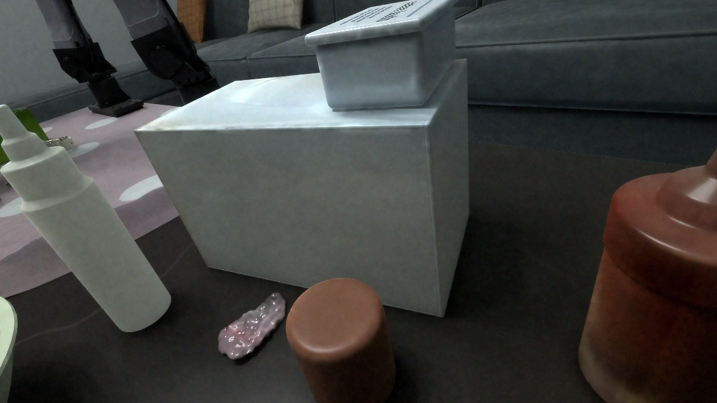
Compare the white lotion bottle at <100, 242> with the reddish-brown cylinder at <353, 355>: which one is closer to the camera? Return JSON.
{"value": "reddish-brown cylinder"}
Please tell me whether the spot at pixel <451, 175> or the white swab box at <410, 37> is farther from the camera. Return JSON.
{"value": "spot at pixel <451, 175>"}
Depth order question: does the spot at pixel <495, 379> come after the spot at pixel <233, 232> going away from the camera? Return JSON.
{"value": false}
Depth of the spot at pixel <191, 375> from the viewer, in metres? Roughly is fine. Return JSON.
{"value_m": 0.20}
